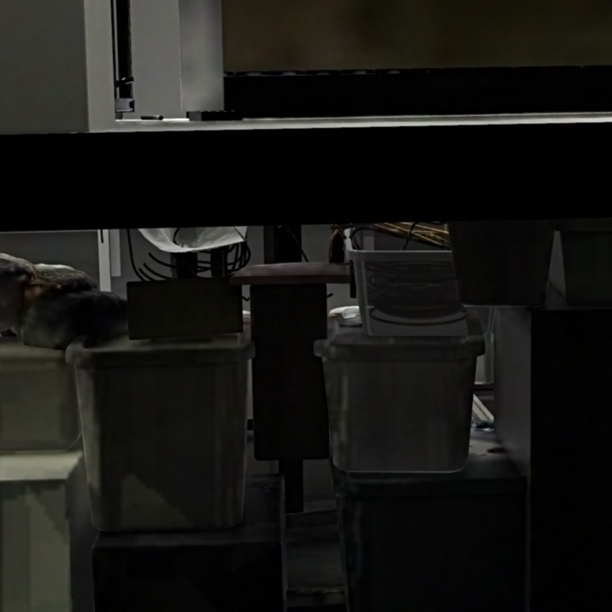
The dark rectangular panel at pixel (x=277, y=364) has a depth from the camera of 2.19 metres.
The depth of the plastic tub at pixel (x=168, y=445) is 2.16 metres.
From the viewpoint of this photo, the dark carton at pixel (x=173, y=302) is 2.23 metres away.
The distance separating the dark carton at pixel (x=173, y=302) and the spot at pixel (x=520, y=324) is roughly 0.57 metres.
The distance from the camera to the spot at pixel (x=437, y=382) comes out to 2.15 metres.
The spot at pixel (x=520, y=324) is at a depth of 2.18 metres.
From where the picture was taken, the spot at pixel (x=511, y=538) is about 2.17 metres away.
